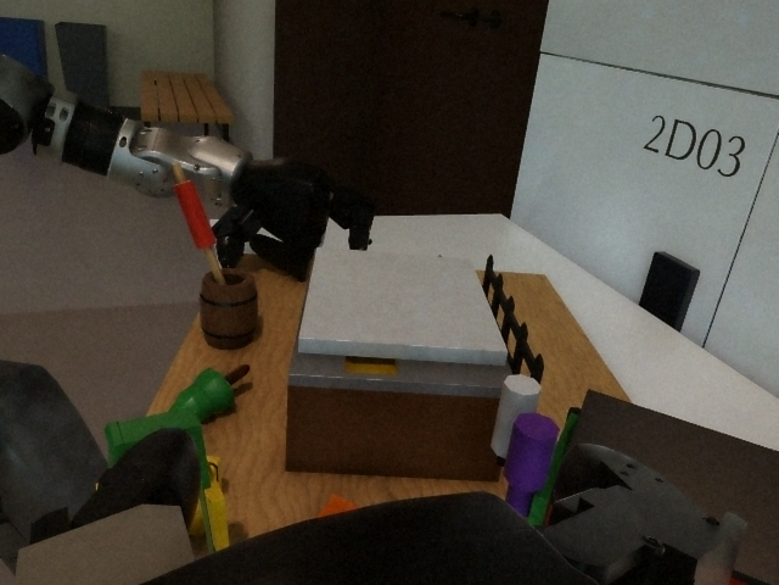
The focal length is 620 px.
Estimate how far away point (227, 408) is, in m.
0.391
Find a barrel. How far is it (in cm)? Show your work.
Position in the image: (228, 318)
Endpoints: (228, 268), (228, 349)
Apparent size = 349 − 268 = 81 px
Real size ≈ 6.2 cm
Distance = focal length × real size ÷ apparent size = 620 × 6.2 ÷ 81 = 47.5 cm
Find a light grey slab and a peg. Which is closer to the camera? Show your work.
Light grey slab: pixel (364, 293), depth ≈ 40.4 cm
Peg: pixel (539, 443), depth ≈ 19.7 cm
Depths: 19.7 < 40.4
Closer to the camera: peg
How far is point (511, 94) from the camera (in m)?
1.747
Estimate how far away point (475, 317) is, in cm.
38.7
